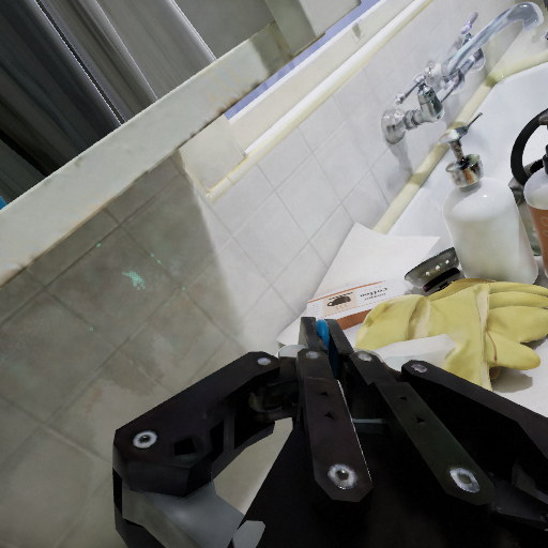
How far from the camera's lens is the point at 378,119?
2.271ft

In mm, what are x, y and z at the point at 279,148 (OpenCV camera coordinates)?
(10, -204, 550)

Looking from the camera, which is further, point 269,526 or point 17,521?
point 17,521

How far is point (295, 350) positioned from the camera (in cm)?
13.7

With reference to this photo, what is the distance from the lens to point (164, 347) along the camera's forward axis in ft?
1.501

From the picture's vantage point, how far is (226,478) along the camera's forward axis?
43.5 cm

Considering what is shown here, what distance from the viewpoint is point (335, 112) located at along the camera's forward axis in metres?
0.618

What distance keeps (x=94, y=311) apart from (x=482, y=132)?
0.966m

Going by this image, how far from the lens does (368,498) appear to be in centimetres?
6.5

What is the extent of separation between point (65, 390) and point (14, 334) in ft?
0.277

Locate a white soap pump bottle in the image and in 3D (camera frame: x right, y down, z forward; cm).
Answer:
(490, 211), at (21.8, -6.3, 34.1)

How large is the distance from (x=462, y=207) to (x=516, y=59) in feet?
2.927

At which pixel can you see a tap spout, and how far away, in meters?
[523,10], 0.534 meters

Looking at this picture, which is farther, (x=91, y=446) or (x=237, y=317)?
(x=237, y=317)

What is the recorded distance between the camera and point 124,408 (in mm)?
432

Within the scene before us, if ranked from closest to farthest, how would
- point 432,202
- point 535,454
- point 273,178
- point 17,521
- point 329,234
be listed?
point 535,454
point 17,521
point 273,178
point 329,234
point 432,202

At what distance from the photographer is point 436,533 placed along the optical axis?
0.063 m

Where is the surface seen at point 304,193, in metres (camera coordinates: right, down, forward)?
(0.053, -0.139, 0.585)

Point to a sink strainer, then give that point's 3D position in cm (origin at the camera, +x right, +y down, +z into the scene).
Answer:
(430, 279), at (20.0, 0.8, 43.2)

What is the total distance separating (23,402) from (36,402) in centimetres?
1.3

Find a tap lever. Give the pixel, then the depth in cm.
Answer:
(399, 96), 58.7 cm
